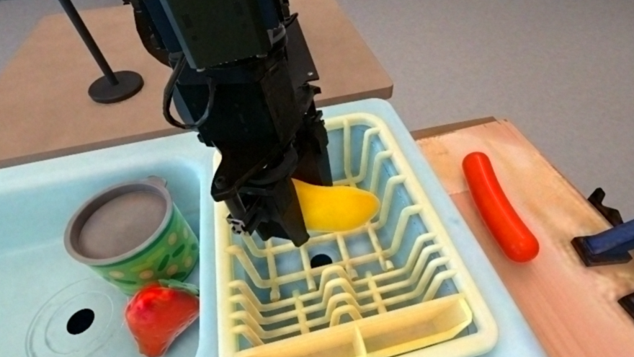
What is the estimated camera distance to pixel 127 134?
441mm

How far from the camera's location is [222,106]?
0.157m

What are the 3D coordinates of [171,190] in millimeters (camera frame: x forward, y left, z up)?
(271, 116, -10)

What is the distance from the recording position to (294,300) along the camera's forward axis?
0.205 meters

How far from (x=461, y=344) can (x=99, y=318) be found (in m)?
0.238

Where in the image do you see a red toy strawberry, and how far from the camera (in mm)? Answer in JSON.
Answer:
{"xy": [172, 311], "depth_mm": 194}

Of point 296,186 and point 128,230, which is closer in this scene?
point 296,186

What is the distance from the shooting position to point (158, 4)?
0.354 ft

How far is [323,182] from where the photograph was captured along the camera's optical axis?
207 mm

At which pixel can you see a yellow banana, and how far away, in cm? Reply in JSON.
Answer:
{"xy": [323, 218], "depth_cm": 18.8}

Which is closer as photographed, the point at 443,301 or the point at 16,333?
the point at 443,301

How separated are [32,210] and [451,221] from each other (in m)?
0.300

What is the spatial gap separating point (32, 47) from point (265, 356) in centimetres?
74.9

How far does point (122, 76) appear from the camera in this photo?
520 millimetres

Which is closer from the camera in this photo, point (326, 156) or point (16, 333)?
point (326, 156)

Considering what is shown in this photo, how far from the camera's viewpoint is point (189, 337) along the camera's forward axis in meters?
0.221

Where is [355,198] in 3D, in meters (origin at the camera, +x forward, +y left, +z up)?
(0.194, -0.023, -0.012)

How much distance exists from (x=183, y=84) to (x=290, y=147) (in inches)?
2.25

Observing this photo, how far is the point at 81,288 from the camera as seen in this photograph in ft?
0.828

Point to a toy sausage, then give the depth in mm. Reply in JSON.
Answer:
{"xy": [519, 250], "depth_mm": 243}
